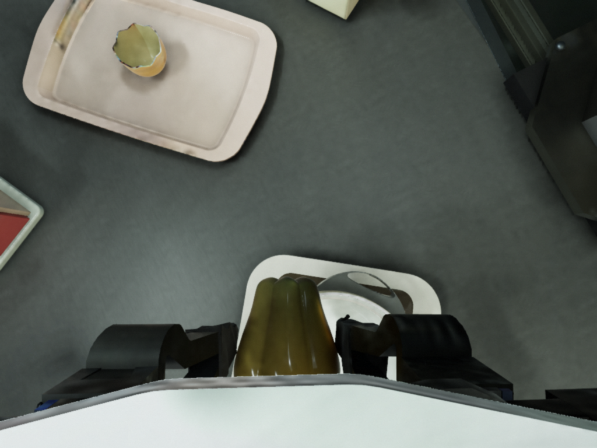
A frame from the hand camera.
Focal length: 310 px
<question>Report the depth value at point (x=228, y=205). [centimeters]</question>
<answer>Approx. 30.0 centimetres.</answer>
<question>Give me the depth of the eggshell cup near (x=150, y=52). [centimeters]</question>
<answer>Approx. 30.9 centimetres.</answer>
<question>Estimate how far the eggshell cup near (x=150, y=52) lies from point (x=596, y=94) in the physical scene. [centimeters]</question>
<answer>Approx. 40.3 centimetres.</answer>
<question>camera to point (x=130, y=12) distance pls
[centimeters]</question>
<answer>Approx. 31.9 centimetres.</answer>
